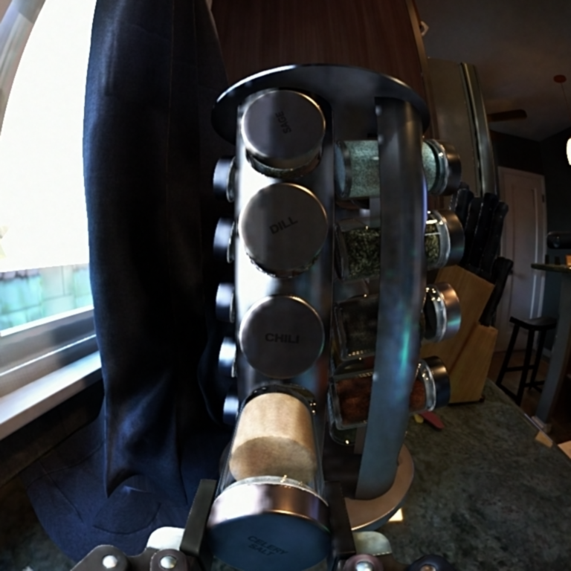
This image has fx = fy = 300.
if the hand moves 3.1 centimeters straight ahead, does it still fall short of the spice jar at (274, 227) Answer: yes
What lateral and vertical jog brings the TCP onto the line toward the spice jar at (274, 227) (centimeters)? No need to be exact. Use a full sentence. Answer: To line the gripper up with the spice jar at (274, 227), it should move 0 centimeters to the right and 11 centimeters up.
